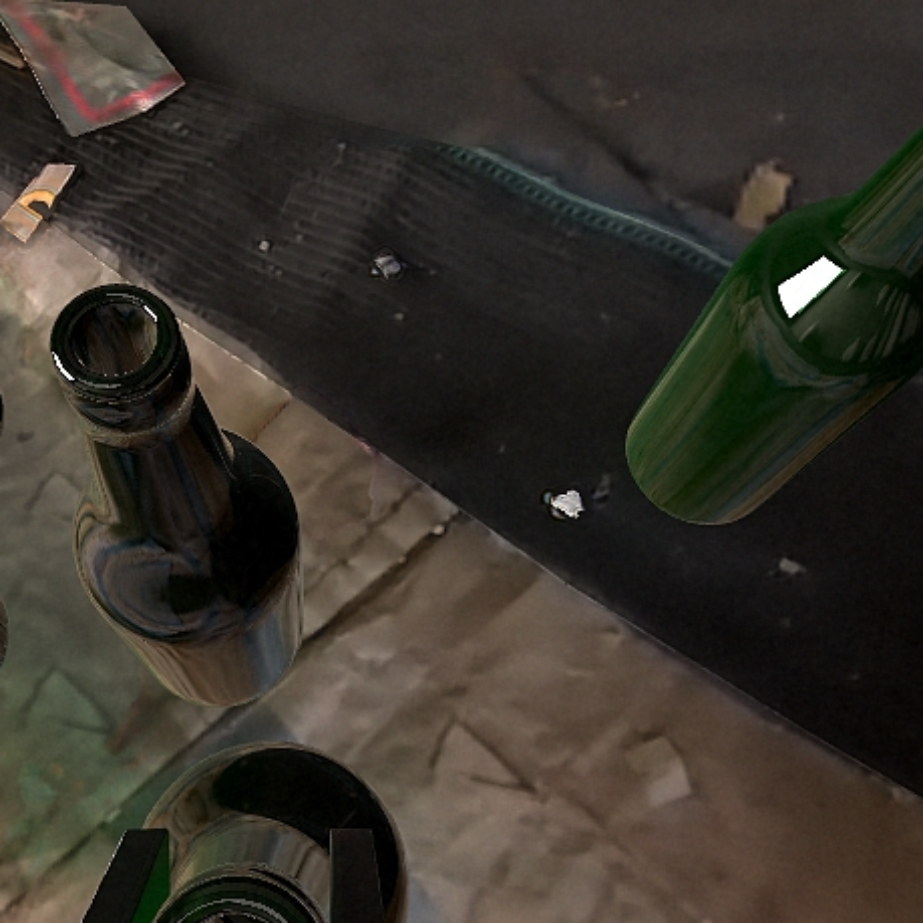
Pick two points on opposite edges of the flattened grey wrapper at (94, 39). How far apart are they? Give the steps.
True size: about 6.8 cm
Edge pixels: (34, 75), (133, 16)
Size in the image = sqrt((133 - 34)^2 + (75 - 16)^2) = 115 px
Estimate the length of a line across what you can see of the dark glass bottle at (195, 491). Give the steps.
True size: about 6.3 cm
Edge pixels: (76, 506), (287, 481)
Size in the image = sqrt((287 - 76)^2 + (506 - 481)^2) = 212 px
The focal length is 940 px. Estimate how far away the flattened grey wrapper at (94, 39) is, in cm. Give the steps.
Distance from the camera = focal length * true size / size in the image = 940 * 6.8 / 115 = 55.6 cm
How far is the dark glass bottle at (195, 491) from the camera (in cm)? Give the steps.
Distance from the camera = focal length * true size / size in the image = 940 * 6.3 / 212 = 27.9 cm
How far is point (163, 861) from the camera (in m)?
0.148
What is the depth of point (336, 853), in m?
0.142
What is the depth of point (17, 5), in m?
0.543
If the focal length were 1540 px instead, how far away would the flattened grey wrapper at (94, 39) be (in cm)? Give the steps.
Distance from the camera = focal length * true size / size in the image = 1540 * 6.8 / 115 = 91.1 cm
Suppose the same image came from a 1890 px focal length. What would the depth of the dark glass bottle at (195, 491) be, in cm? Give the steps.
Distance from the camera = focal length * true size / size in the image = 1890 * 6.3 / 212 = 56.2 cm
